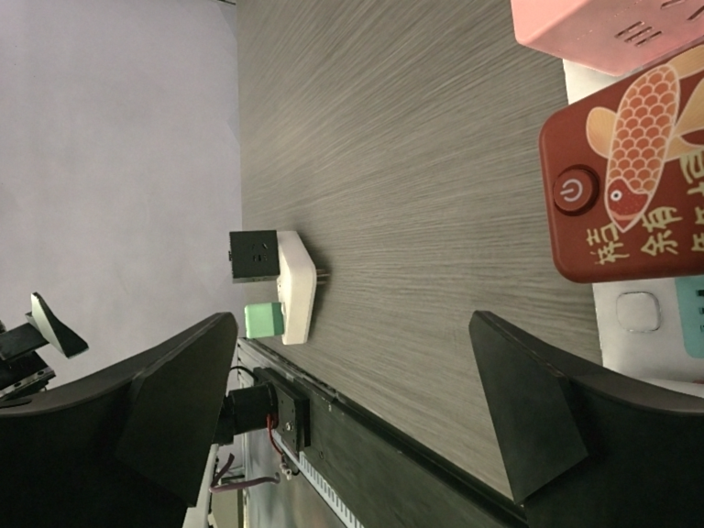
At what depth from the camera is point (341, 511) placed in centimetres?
47.6

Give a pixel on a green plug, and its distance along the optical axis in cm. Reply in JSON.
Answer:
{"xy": [263, 326], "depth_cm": 50.2}

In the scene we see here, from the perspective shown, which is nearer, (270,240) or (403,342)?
(403,342)

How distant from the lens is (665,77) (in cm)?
10.4

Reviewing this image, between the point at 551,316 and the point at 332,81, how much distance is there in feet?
1.169

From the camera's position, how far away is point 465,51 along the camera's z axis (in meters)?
0.283

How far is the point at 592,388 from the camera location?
79mm

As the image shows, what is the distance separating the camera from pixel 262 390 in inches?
23.29

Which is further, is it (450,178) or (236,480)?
(236,480)

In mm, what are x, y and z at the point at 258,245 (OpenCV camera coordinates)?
(-116, -24, 510)

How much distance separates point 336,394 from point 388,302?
182 mm

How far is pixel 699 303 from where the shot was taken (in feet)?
0.480

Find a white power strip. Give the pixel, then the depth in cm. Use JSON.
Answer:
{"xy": [293, 290], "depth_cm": 45.7}

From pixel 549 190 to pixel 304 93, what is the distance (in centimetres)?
46.2

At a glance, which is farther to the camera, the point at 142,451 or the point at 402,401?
the point at 402,401

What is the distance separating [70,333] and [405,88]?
40.1 centimetres

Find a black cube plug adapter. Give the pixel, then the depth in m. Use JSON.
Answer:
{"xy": [245, 263], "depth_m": 0.501}

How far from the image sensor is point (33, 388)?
0.404 meters

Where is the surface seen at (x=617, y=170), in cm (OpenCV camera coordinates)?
(7.4, -2.6, 11.4)

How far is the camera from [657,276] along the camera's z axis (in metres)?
0.109
